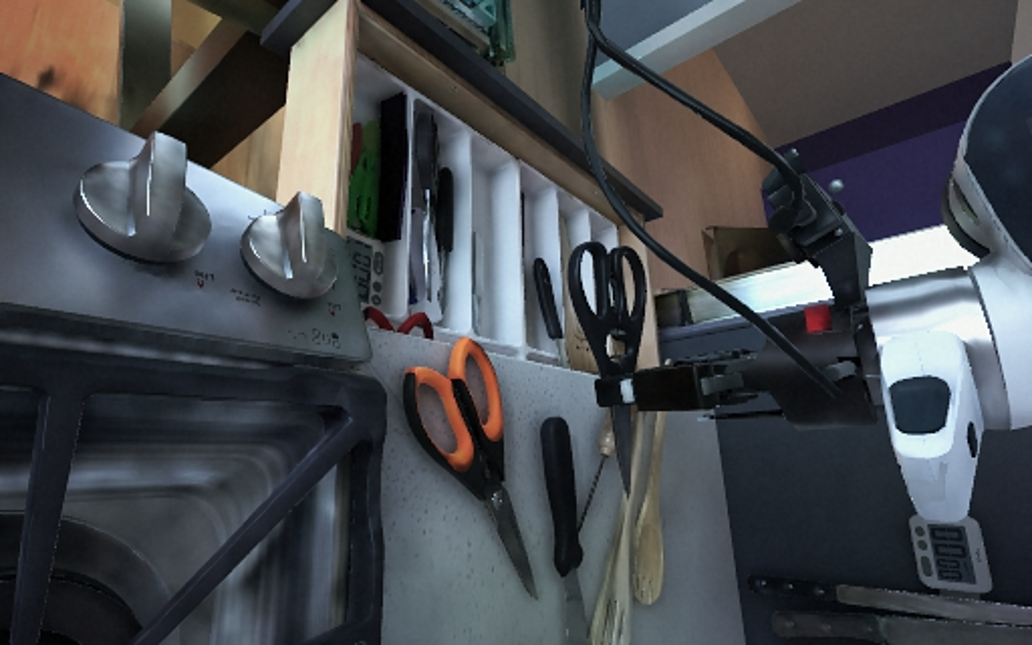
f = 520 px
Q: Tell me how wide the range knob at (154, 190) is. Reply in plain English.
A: Maybe 0.051 meters.
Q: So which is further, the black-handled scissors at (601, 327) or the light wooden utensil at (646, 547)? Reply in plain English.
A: That's the light wooden utensil.
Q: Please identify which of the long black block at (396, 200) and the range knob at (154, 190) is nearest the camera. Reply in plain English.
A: The range knob, it seems.
